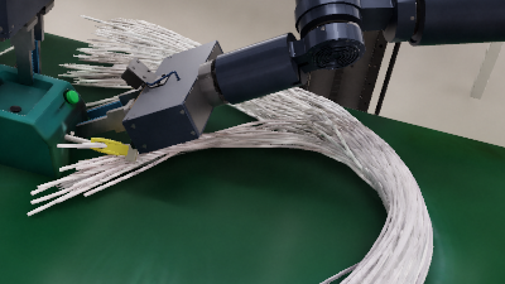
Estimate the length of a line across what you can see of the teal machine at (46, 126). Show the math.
True size ≈ 11.7 cm
Opposite edges: (35, 172), (59, 79)
Size in the image = √((59 − 35)² + (172 − 79)²) = 96 px
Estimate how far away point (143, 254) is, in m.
0.69
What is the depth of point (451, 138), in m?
0.92
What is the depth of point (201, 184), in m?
0.79
